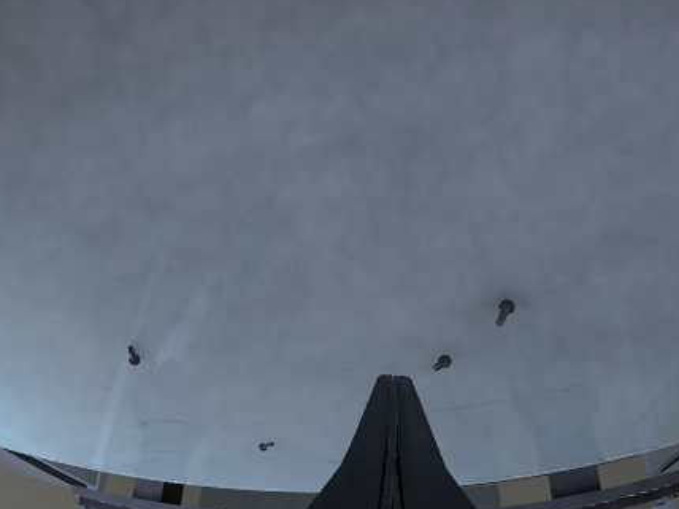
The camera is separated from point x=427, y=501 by 6.3 cm.
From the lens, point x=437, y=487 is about 6.6 cm away.
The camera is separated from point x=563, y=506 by 33.3 cm.
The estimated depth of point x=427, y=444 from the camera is 7.8 cm.
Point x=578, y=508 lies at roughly 33.1 cm from the camera.
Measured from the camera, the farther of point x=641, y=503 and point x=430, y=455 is point x=641, y=503.
